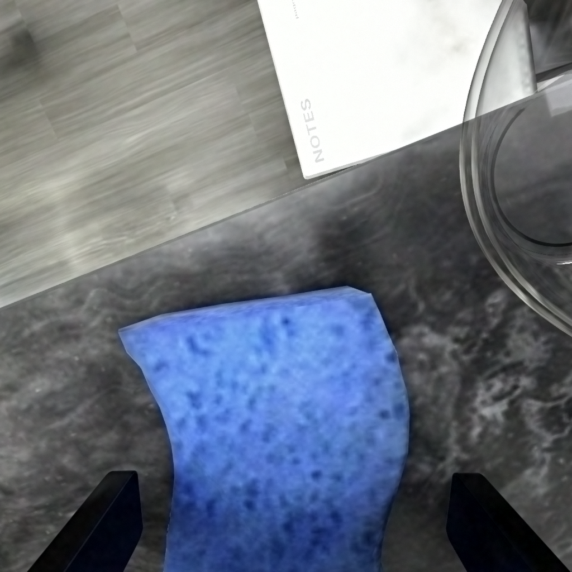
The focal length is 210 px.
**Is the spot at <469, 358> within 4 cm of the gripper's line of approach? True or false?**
False.

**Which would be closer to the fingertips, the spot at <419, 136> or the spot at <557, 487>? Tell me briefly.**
That would be the spot at <557, 487>.

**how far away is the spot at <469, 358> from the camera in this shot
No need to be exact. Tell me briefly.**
Somewhere near 8 cm.

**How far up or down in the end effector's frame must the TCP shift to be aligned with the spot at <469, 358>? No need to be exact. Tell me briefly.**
It's 3 cm up in the gripper's frame.

